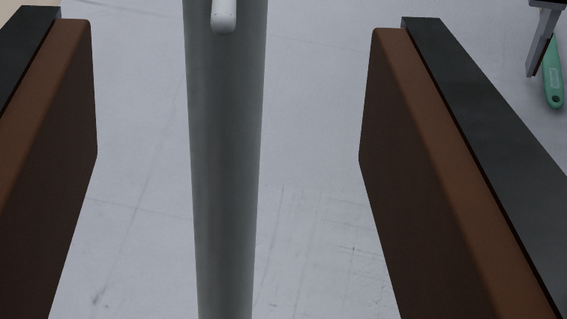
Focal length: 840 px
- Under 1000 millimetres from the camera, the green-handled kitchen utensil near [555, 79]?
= Yes.
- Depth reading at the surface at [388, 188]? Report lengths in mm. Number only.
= 72
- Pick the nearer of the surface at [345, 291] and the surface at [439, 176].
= surface at [439, 176]
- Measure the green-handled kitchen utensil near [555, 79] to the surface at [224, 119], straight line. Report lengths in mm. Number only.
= 548
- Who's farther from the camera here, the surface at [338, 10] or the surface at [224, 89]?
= surface at [338, 10]
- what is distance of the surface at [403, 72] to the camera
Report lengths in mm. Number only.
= 71
